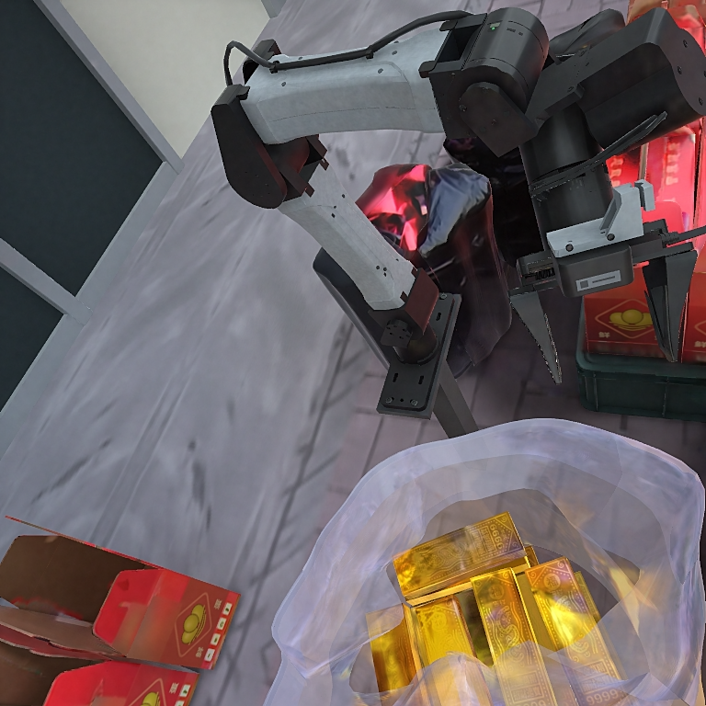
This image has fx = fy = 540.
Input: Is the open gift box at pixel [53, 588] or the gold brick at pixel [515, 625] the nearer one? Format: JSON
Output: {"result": "gold brick"}
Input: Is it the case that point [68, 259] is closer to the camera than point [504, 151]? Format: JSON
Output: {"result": false}
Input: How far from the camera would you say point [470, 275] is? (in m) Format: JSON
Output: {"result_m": 1.049}
